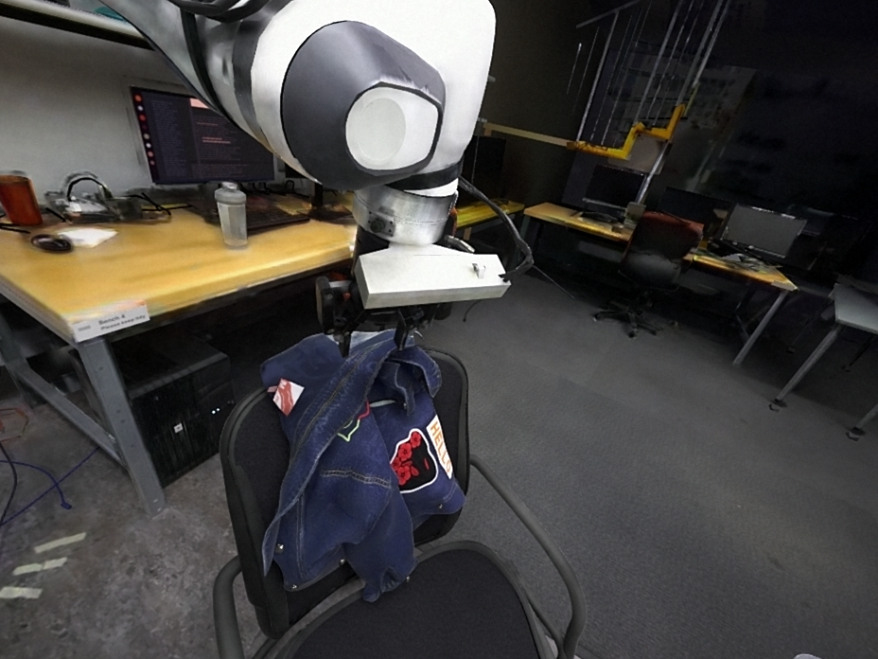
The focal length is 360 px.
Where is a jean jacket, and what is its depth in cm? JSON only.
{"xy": [362, 504], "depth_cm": 55.1}
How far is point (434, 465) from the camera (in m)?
0.71
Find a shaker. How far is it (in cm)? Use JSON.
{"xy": [227, 206], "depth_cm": 134.7}
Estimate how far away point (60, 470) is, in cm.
130.9
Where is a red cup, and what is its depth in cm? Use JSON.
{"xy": [23, 209], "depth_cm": 121.3}
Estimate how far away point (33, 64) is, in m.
1.25
